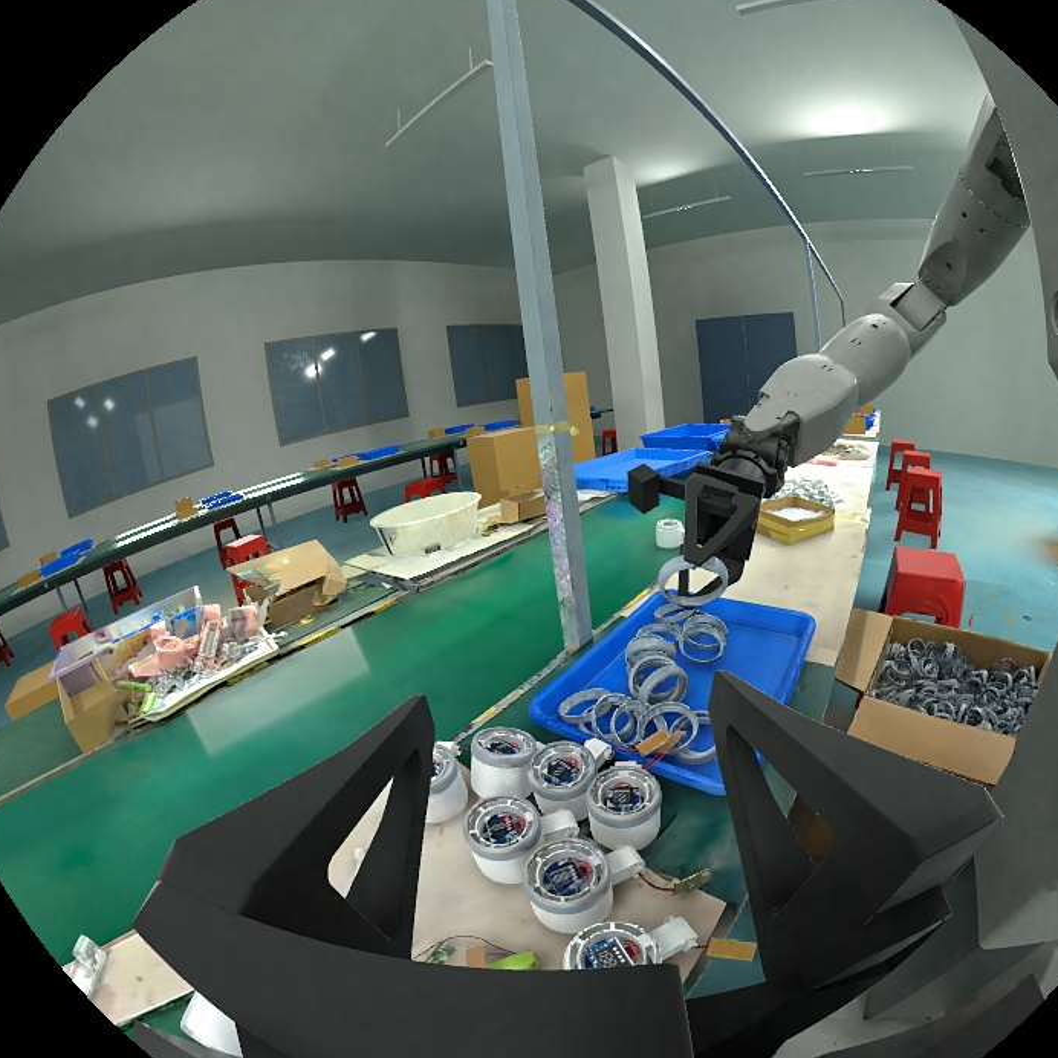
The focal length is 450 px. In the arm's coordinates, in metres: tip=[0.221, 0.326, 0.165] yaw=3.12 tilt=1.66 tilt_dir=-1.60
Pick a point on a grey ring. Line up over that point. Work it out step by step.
Grey ring: pixel (679, 561)
Where the gripper would land: (610, 960)
Error right in the image ≈ 0.086 m
Error up in the image ≈ 0.235 m
Image right, in the arm's axes = (cos(yaw), sin(yaw)) = (cos(3.12), sin(3.12)) = (-1.000, 0.022)
Image up, in the arm's axes = (-sin(yaw), cos(yaw)) = (-0.022, -1.000)
Move = error right · image right + error up · image up = 0.086 · (-1.000, 0.022) + 0.235 · (-0.022, -1.000) = (-0.091, -0.233) m
Goal = tip + move = (0.221, 0.326) + (-0.091, -0.233) = (0.130, 0.093) m
Distance to move = √((-0.091)² + (-0.233)²) = 0.250 m
Lined up before moving (within 0.02 m)? 0.250 ≥ 0.02, so no
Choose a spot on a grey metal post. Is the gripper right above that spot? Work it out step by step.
Grey metal post: pixel (561, 493)
Where the gripper would land: (610, 960)
Error right in the image ≈ -0.003 m
Error up in the image ≈ 0.427 m
Image right, in the arm's axes = (cos(yaw), sin(yaw)) = (cos(3.12), sin(3.12)) = (-1.000, 0.022)
Image up, in the arm's axes = (-sin(yaw), cos(yaw)) = (-0.022, -1.000)
Move = error right · image right + error up · image up = -0.003 · (-1.000, 0.022) + 0.427 · (-0.022, -1.000) = (-0.006, -0.427) m
Goal = tip + move = (0.221, 0.326) + (-0.006, -0.427) = (0.215, -0.101) m
Distance to move = √((-0.006)² + (-0.427)²) = 0.427 m
Lined up (within 0.02 m)? 0.427 ≥ 0.02, so no
